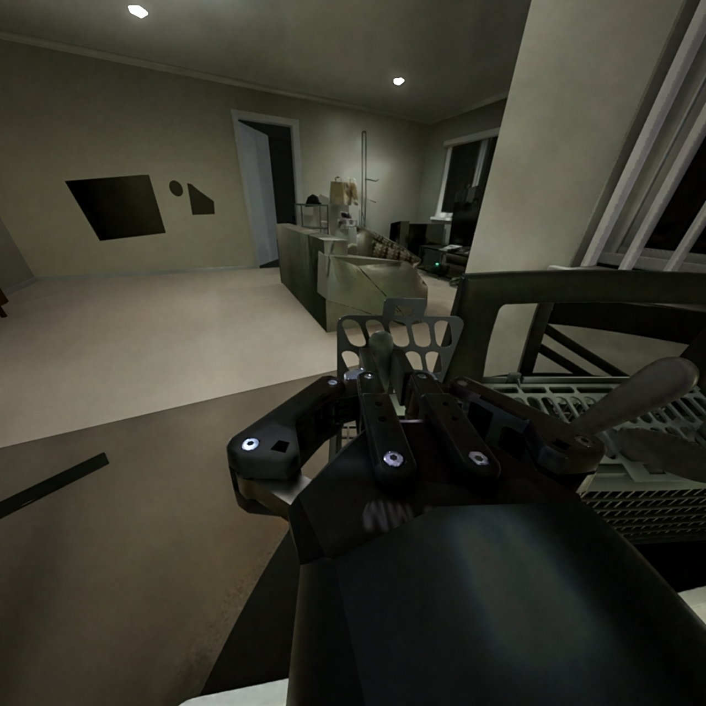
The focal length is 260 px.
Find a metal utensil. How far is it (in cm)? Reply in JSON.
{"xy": [664, 385], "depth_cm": 11.7}
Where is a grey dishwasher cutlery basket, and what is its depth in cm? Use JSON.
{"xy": [458, 351], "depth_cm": 20.7}
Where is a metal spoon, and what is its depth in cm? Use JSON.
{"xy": [658, 445], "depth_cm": 16.2}
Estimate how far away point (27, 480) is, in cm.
104.0
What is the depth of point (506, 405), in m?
0.108
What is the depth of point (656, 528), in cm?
22.8
